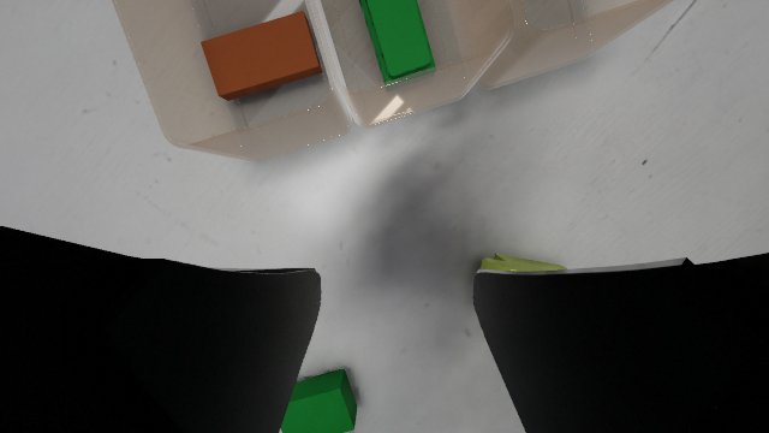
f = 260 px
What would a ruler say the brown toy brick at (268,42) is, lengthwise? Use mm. Approx. 65 millimeters
